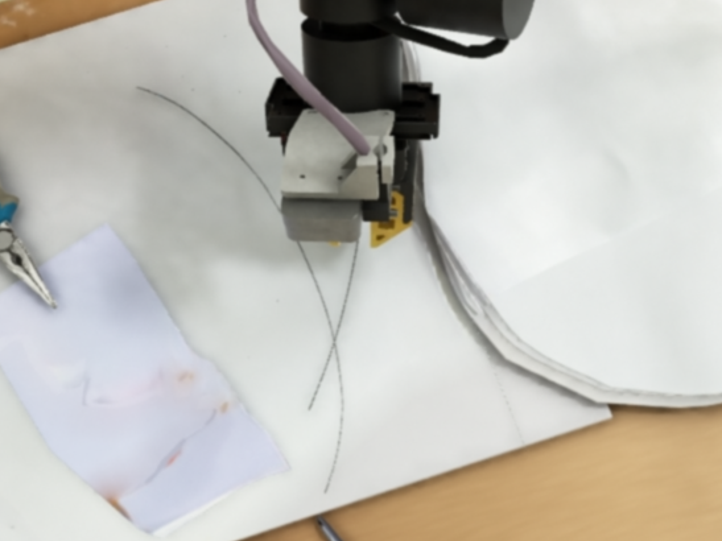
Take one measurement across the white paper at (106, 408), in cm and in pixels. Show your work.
Actual size ≈ 11.0 cm
Edge pixels: (51, 452), (188, 346)
Size in pixels = √((188 − 51)² + (452 − 346)²) = 173 px
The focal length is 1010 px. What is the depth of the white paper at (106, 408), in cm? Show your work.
Depth = focal length × actual size ÷ size in pixels = 1010 × 11.0 ÷ 173 = 64.2 cm
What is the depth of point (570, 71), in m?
0.704
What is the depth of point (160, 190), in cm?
70.7
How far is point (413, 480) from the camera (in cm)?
63.2
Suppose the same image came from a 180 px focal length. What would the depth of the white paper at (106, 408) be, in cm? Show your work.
Depth = focal length × actual size ÷ size in pixels = 180 × 11.0 ÷ 173 = 11.4 cm
